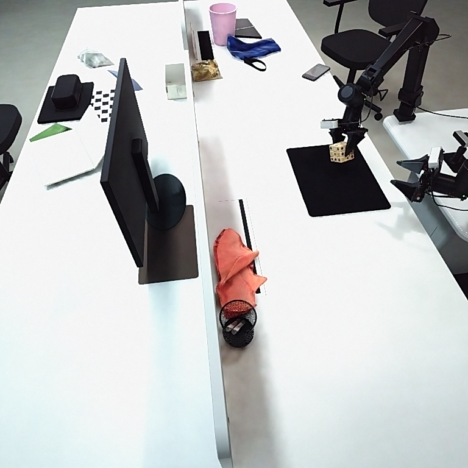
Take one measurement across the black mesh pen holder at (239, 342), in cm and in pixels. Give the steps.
Actual span ≈ 8.2 cm
Edges: (220, 323), (255, 323)
Span in pixels = 255 − 220 = 35 px
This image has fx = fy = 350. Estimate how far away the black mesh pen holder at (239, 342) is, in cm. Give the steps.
Depth = focal length × actual span ÷ span in pixels = 350 × 8.2 ÷ 35 = 82.0 cm
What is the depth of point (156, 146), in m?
1.405
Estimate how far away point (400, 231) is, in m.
1.114
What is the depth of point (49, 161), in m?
1.318
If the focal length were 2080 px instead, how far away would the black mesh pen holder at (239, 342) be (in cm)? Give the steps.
Depth = focal length × actual span ÷ span in pixels = 2080 × 8.2 ÷ 35 = 487.3 cm
